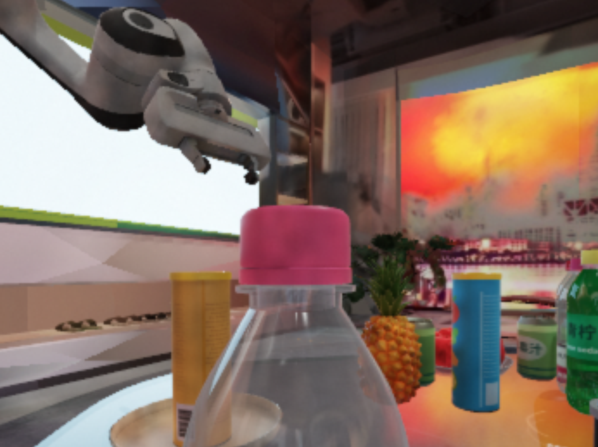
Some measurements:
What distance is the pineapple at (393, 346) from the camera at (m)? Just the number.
0.556

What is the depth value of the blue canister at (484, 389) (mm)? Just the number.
550

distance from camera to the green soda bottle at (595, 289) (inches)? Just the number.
20.7

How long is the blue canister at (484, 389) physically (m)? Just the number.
0.200

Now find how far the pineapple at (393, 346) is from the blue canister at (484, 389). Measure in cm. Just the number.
14.3

